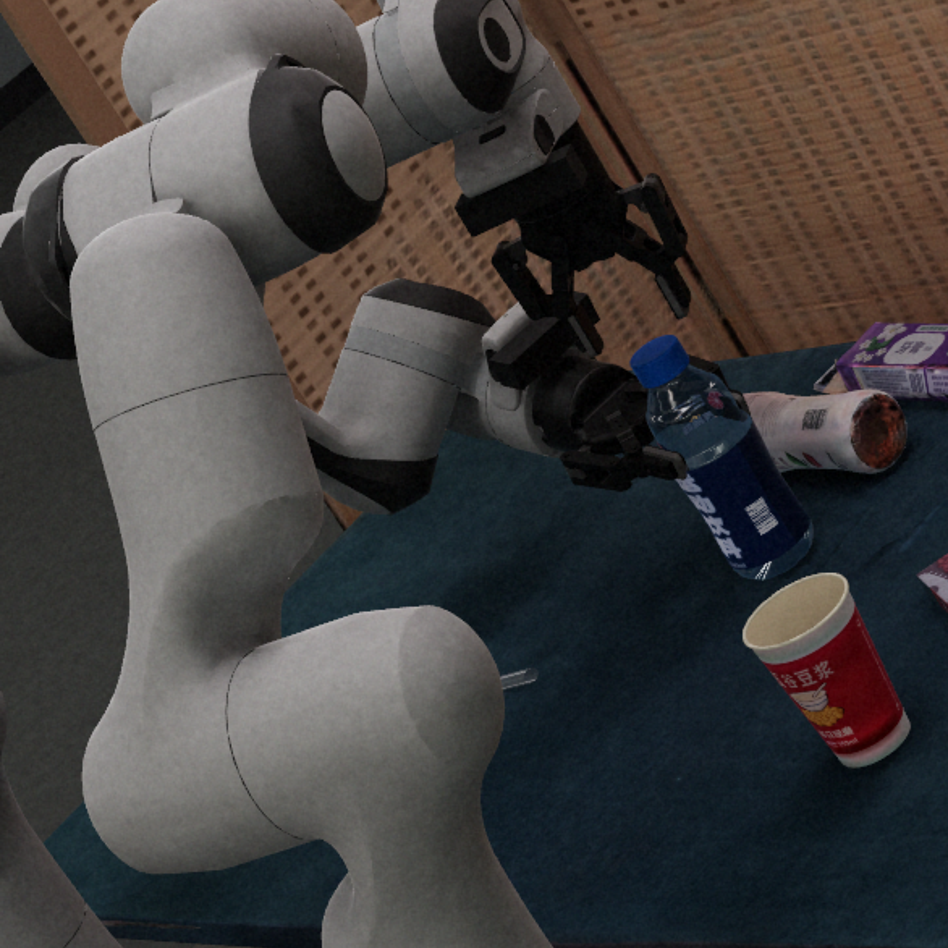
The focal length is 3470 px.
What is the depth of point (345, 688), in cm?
182.3
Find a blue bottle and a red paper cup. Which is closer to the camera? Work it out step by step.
Blue bottle: pixel (767, 507), depth ≈ 258.5 cm
Red paper cup: pixel (817, 633), depth ≈ 225.0 cm
Depths: 225.0 < 258.5
Answer: red paper cup
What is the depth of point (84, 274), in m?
1.889
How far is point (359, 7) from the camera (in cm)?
322.1
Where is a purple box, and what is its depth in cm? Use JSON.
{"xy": [945, 364], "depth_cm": 270.5}
